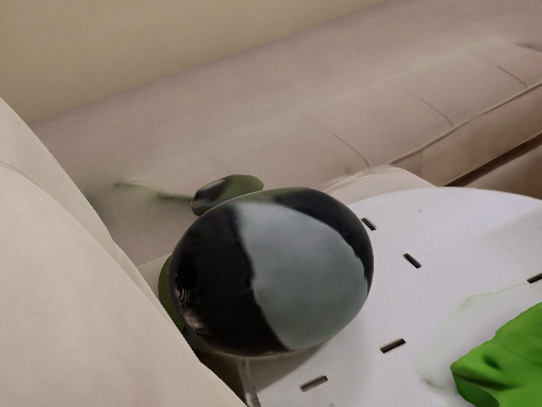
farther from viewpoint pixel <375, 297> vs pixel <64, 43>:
Pixel <64, 43>
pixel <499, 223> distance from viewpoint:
27.7in
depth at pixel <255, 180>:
25.0in
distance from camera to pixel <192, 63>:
51.9in
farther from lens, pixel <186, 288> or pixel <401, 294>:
Pixel <401, 294>
